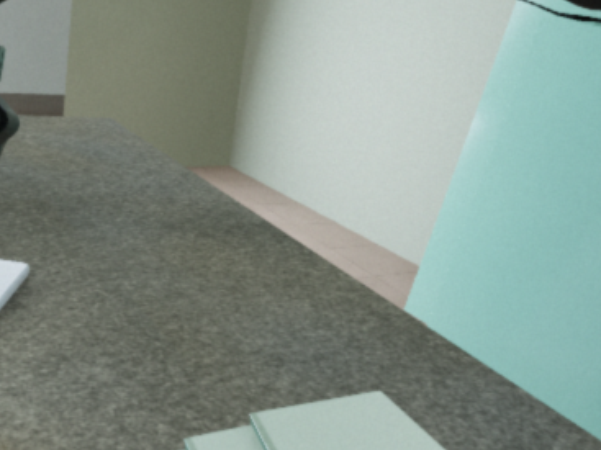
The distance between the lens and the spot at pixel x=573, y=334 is 2028 mm.
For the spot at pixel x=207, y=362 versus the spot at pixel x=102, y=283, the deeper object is the spot at pixel x=102, y=283.
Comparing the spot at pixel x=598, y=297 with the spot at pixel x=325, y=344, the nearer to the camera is the spot at pixel x=325, y=344.
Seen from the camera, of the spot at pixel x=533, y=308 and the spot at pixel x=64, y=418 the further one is the spot at pixel x=533, y=308.
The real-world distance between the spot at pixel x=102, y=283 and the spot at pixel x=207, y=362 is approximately 167 mm.
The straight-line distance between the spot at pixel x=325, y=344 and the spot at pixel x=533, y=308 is 1565 mm.
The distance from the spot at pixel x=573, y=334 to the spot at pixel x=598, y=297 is 117 mm.
